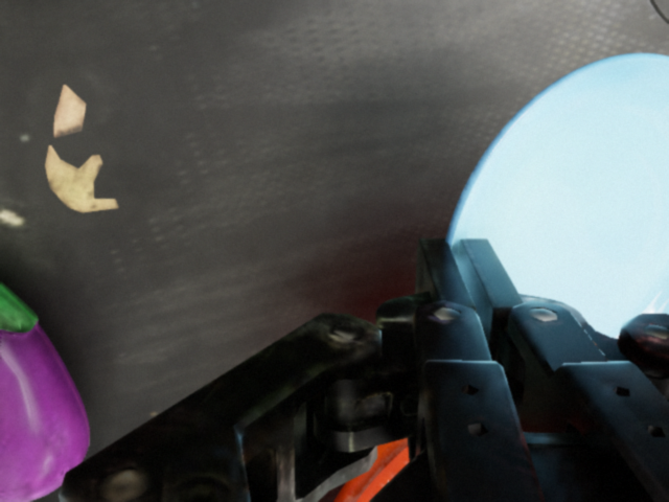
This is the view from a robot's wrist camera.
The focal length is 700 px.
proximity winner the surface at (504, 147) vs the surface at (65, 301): surface at (504, 147)
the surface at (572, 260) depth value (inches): 7.6
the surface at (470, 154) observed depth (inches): 9.7
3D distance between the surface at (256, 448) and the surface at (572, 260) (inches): 4.8
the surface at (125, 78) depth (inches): 8.1
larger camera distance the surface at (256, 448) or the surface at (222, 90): surface at (222, 90)
